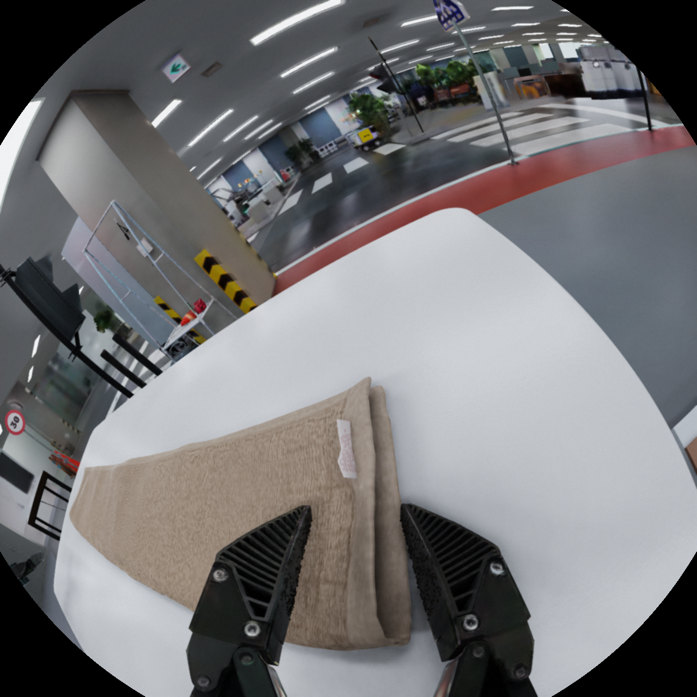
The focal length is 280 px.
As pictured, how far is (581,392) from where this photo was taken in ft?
0.36

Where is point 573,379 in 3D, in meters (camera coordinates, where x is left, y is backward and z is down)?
(-0.124, -0.118, 0.017)

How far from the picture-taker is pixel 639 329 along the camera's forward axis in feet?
2.17

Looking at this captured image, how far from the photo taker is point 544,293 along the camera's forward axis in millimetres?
160

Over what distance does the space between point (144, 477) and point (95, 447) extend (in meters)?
0.54

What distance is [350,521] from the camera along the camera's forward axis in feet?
0.40

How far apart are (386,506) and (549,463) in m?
0.09

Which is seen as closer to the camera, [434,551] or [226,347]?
[434,551]

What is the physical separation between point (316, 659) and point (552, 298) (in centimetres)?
26.8

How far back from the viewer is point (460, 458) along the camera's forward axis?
5.11 inches

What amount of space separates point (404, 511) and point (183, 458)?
8.77 inches

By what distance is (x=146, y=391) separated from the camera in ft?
1.56

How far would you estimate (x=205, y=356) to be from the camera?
1.285 ft

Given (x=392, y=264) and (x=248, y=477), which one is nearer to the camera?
(x=248, y=477)

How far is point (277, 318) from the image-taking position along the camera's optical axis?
335 mm

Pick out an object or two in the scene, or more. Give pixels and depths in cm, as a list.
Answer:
- rack (197,320): 176.5 cm

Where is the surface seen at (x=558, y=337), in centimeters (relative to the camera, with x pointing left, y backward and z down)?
(-12.9, -13.7, -0.7)

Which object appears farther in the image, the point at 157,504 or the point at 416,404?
the point at 157,504
